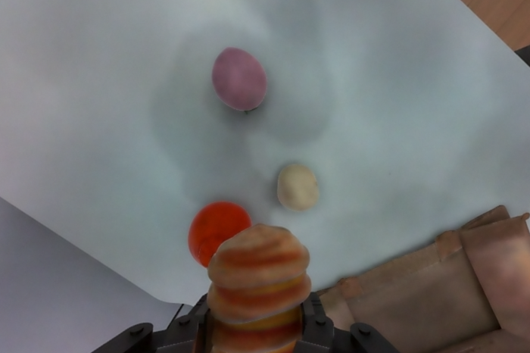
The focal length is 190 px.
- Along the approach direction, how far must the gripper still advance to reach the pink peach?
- about 0.048 m
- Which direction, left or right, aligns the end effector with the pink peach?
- left
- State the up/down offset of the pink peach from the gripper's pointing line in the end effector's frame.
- 0.188 m up
